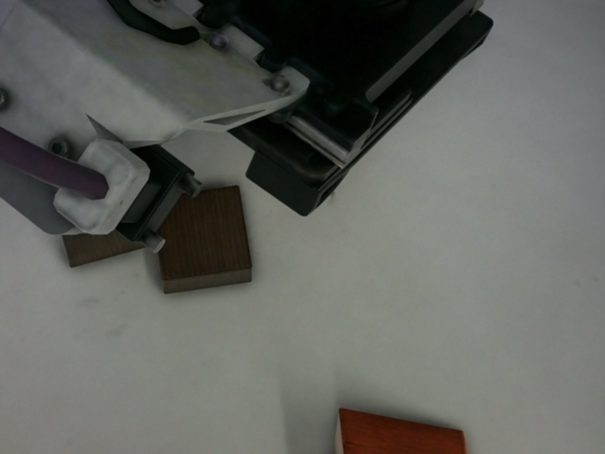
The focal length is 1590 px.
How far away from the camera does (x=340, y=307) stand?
0.531 m

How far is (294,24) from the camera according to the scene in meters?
0.420

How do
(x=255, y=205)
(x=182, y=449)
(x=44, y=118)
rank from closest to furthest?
(x=44, y=118)
(x=182, y=449)
(x=255, y=205)

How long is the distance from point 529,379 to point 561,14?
139 millimetres

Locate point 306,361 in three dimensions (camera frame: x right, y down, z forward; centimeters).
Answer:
(0.1, 4.4, 52.4)

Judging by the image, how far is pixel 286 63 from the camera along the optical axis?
0.413 m

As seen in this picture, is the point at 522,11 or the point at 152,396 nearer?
the point at 152,396

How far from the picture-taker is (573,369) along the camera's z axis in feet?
1.726

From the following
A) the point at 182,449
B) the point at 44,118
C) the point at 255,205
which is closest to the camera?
the point at 44,118

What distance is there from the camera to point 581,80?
567mm

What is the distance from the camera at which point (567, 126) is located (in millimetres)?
560

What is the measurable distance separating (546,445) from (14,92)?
22.4 centimetres

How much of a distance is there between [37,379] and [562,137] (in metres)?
0.199

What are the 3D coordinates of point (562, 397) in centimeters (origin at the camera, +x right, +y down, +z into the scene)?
(8.5, 5.6, 52.2)

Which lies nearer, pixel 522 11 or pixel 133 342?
pixel 133 342

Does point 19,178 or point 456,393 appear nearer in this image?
point 19,178

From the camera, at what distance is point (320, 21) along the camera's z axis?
0.418 m

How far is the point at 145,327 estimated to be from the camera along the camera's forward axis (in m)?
0.526

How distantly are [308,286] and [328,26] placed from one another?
136mm

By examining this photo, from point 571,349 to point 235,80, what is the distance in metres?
0.185

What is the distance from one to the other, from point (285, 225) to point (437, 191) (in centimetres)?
5.4

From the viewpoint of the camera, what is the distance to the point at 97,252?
52.7 cm

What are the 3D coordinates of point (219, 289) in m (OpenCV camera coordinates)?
(-0.028, 0.021, 0.532)
